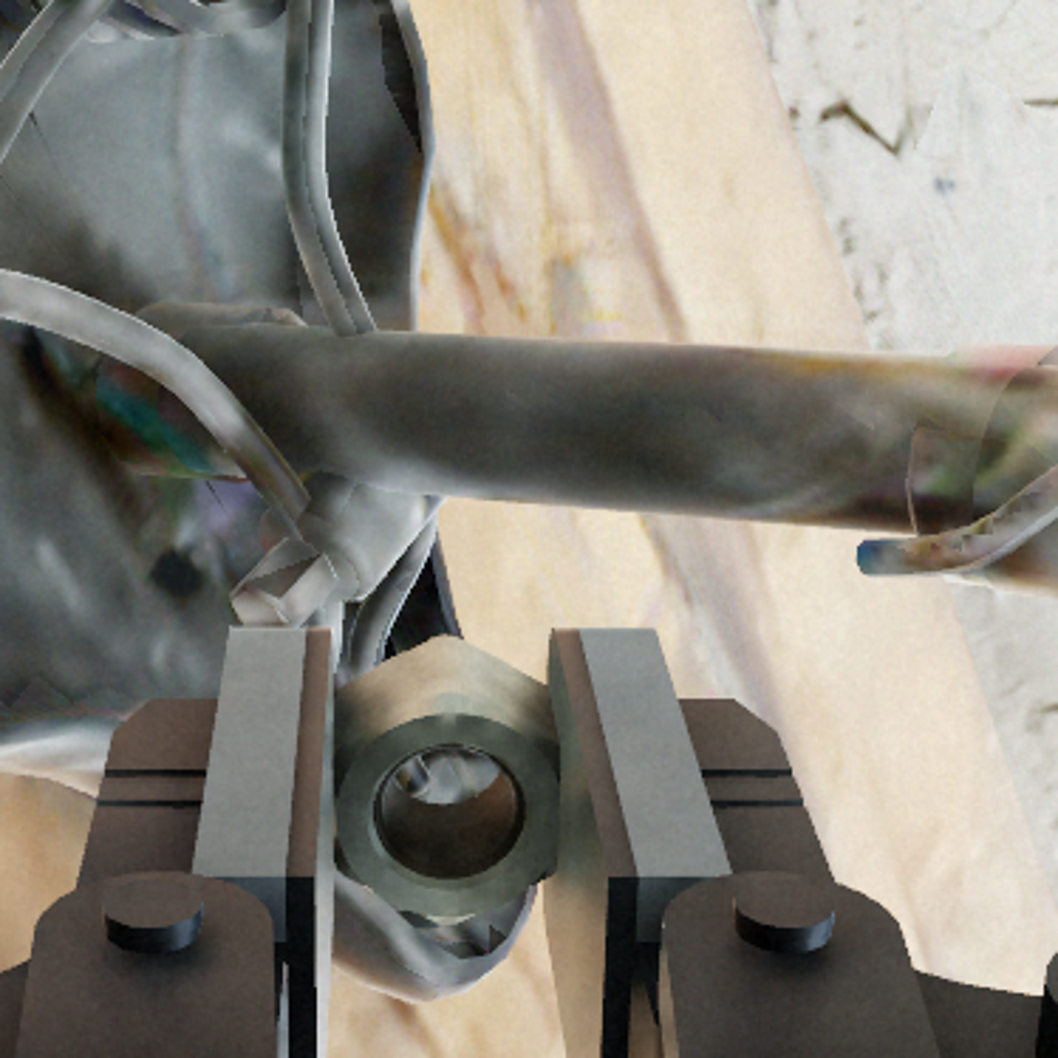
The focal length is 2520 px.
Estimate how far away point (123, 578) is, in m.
0.43
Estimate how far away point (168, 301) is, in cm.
41.8
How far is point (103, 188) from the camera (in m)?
0.42
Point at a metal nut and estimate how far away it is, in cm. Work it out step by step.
Position in the image: (420, 855)
Opposite edges: (445, 633), (445, 925)
Span in pixels = 925 − 633 = 292 px
Physical span ≈ 1.9 cm
Depth = focal length × physical span ÷ span in pixels = 2520 × 1.9 ÷ 292 = 16.4 cm
